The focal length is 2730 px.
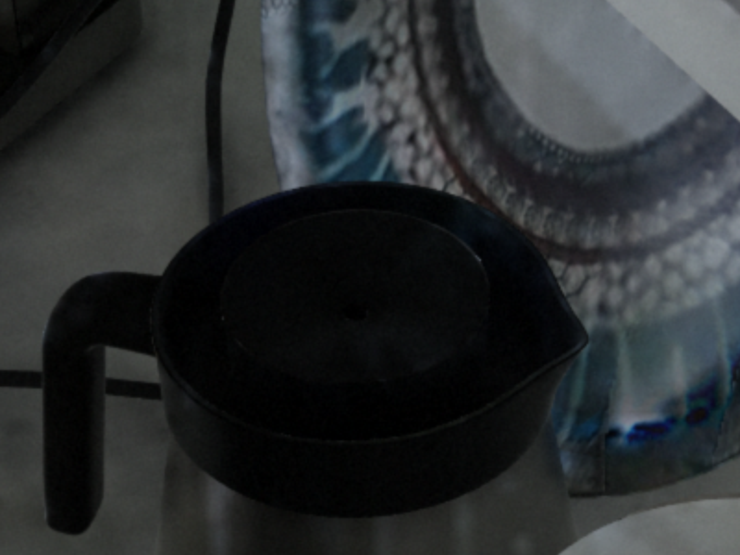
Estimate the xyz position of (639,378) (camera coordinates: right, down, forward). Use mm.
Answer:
(99, 37, 1007)

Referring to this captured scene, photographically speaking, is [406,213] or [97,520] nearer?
[406,213]

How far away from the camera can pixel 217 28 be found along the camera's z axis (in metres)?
1.224

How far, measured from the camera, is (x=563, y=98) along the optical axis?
1051mm

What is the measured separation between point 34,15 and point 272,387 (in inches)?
16.40

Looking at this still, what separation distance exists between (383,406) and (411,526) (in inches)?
1.59

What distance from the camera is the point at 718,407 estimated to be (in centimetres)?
96.7

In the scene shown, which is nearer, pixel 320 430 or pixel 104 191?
pixel 320 430

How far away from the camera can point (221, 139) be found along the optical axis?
121.8 cm

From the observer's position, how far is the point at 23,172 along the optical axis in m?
1.235

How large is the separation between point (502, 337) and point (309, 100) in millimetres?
285

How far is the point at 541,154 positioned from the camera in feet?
3.472

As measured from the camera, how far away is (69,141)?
125.2 centimetres

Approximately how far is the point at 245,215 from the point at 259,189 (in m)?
0.291

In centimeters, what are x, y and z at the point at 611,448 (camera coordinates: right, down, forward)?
(8.9, 6.3, 100.5)

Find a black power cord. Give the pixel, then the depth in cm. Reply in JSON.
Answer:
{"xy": [213, 69], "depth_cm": 122.0}

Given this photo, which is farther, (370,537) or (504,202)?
(504,202)

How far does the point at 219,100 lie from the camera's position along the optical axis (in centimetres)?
122.1
